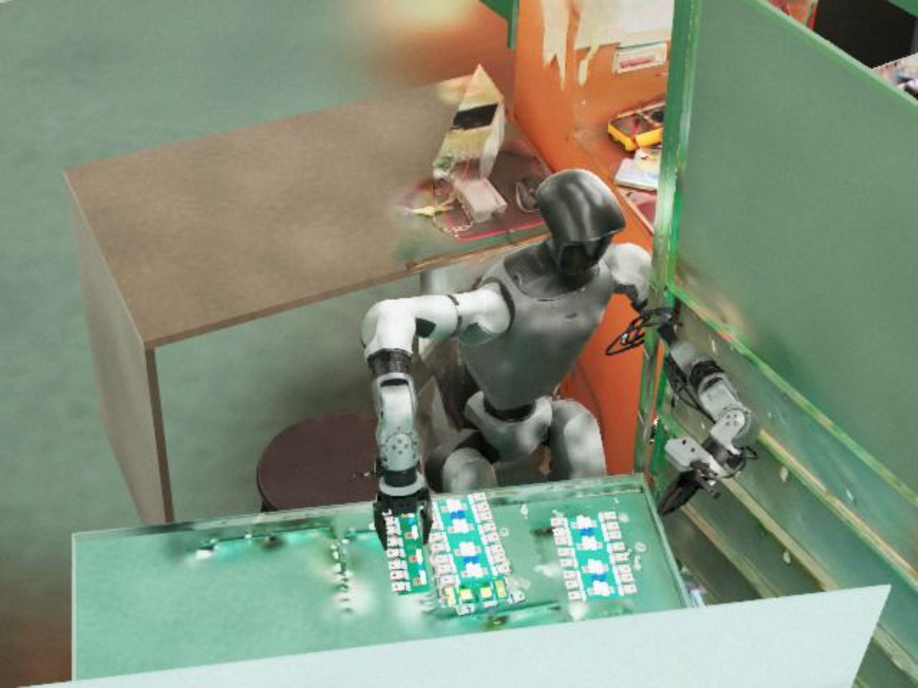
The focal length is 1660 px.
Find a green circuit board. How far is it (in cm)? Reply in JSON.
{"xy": [494, 588], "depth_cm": 245.1}
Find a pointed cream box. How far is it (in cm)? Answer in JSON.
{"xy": [478, 155], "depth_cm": 331.3}
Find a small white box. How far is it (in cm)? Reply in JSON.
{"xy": [484, 204], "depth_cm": 330.7}
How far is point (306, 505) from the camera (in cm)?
311.7
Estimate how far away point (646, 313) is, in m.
2.646
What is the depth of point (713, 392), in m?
2.526
